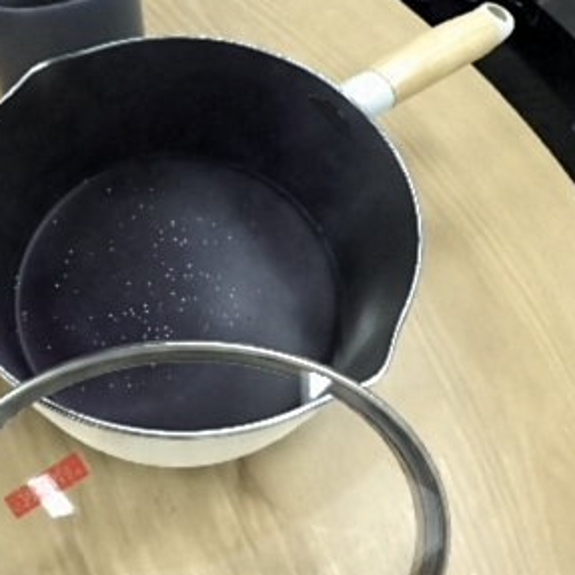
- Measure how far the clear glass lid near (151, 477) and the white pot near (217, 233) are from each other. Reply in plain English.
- Roughly 15.0cm in a straight line.
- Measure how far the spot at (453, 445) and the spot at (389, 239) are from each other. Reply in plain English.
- Roughly 10.3cm in a straight line.
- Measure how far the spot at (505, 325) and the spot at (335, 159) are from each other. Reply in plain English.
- Roughly 13.0cm in a straight line.
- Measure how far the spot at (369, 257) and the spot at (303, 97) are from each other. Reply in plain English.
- Roughly 7.3cm in a straight line.
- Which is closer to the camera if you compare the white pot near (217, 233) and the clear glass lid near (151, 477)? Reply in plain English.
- The clear glass lid, it seems.
